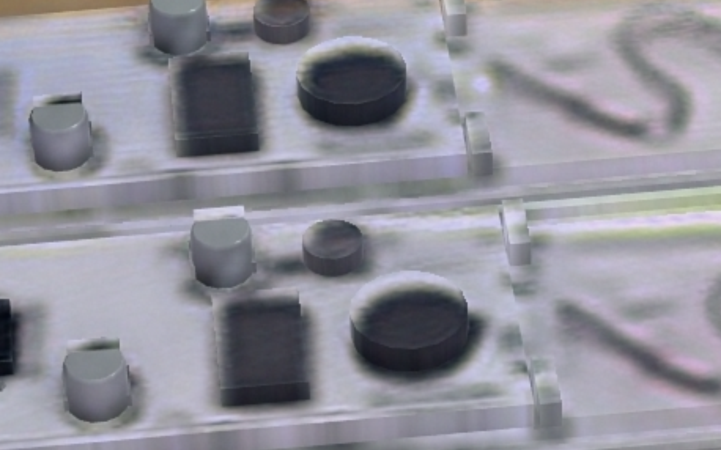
What's the camera's distance to the spot at pixel (x=254, y=307)?
A. 37.5 cm
B. 76.3 cm
Answer: A
Estimate, in the real 3D scene, the distance from the spot at pixel (x=22, y=85) to the spot at pixel (x=254, y=307).
A. 4.4 cm
B. 2.8 cm
Answer: A
What's the distance from my viewpoint to the spot at pixel (x=7, y=315)?
A. 37.6 cm
B. 22.4 cm
Answer: A
